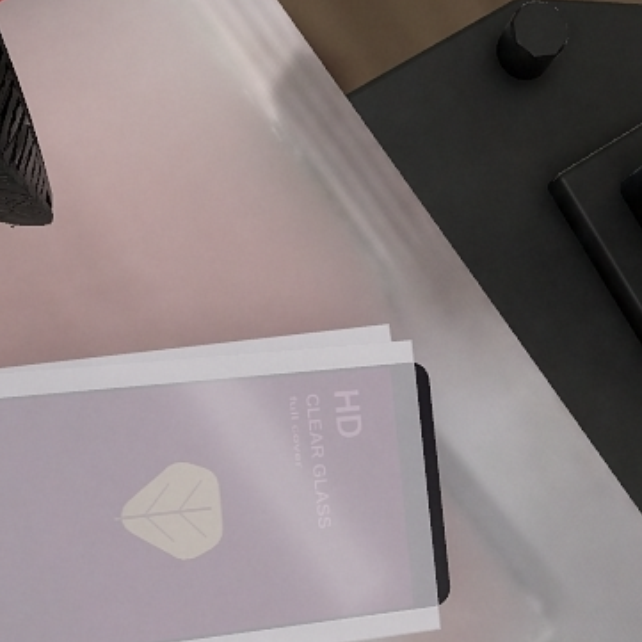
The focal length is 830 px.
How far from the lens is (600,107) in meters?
0.800

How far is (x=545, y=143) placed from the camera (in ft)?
2.592

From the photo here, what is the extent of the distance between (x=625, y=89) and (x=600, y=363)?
266 millimetres

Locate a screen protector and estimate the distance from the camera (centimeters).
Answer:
(429, 431), 24.9 centimeters

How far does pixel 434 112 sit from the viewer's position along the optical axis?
2.573 ft

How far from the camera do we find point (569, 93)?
79.9cm

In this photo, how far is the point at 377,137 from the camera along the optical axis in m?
0.776

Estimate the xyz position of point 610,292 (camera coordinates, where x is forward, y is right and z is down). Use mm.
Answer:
(772, 274, -27)

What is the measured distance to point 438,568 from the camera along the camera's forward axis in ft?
0.799

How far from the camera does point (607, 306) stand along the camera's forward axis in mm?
773

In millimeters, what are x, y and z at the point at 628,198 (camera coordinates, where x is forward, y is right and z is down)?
(749, 280, -111)

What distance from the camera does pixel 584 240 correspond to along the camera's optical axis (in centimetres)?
76.8

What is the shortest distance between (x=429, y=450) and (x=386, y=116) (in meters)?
0.577
